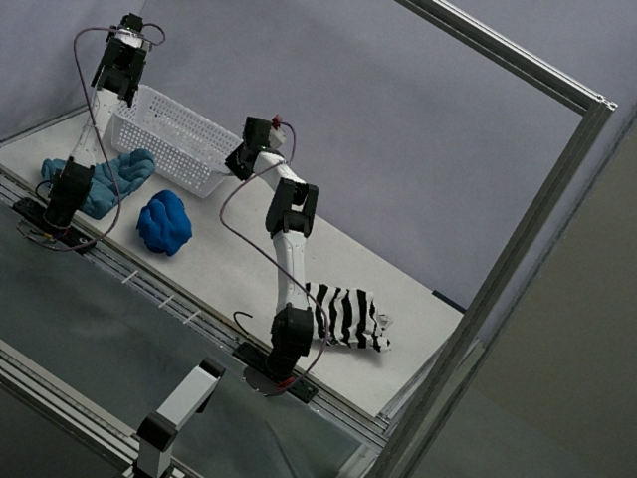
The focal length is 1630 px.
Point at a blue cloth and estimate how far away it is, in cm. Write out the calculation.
Position in the image: (158, 229)
Opposite edges: (146, 206), (184, 243)
Span in pixels = sqrt((184 - 146)^2 + (243 - 206)^2) = 53 px
Physical span: about 12.6 cm
Distance = focal length * physical span / span in pixels = 1630 * 12.6 / 53 = 387.5 cm
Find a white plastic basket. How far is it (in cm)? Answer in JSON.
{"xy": [132, 136], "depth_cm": 422.0}
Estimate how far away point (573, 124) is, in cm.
404.4
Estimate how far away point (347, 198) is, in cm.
433.6
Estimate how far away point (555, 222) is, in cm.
413.8
